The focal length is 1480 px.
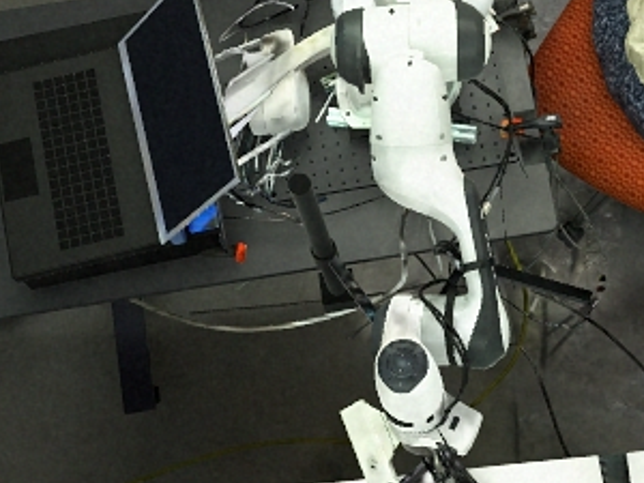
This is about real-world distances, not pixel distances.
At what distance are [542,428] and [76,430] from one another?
1037 mm

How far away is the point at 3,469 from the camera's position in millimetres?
3331

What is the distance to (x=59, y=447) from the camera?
333.3 centimetres

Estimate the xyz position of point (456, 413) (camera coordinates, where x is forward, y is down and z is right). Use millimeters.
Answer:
(2031, 237, 185)

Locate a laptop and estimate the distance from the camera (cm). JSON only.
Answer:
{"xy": [132, 155], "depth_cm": 258.8}

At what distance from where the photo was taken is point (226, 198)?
2.673 metres

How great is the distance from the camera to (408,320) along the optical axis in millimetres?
1978

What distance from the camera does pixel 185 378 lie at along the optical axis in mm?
3351

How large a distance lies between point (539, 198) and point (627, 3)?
1.658 ft

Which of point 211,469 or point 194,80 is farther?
point 211,469

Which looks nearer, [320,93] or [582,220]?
[320,93]

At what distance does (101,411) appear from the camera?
10.986 ft

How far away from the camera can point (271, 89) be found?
8.539 feet

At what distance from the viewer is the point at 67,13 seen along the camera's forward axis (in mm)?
2820

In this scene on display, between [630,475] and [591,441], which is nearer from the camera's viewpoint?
[630,475]

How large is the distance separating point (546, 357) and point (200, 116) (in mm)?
1195

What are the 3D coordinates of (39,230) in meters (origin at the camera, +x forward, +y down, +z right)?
(2.562, -0.018, -0.480)

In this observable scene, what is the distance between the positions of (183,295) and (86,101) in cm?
87.3
